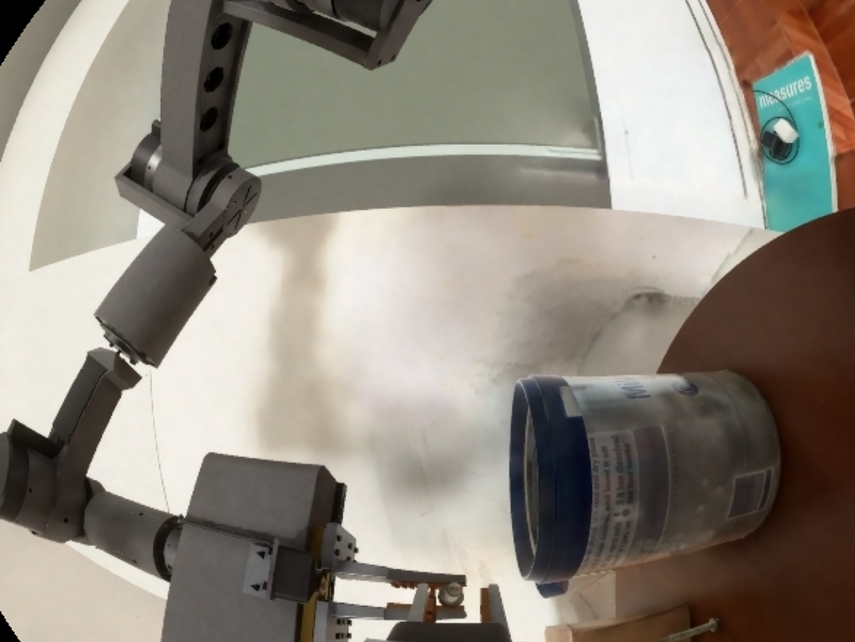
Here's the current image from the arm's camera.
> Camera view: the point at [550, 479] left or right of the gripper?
right
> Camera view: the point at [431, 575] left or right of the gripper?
left
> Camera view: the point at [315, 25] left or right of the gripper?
left
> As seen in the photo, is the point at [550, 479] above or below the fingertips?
above
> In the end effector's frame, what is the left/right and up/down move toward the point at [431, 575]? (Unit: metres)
0.014 metres left, 0.014 metres down
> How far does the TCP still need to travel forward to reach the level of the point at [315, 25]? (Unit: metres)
0.034 metres
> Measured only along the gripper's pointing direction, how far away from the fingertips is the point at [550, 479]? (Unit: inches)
1.6 inches
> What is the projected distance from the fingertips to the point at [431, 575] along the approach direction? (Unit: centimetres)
3.5 centimetres
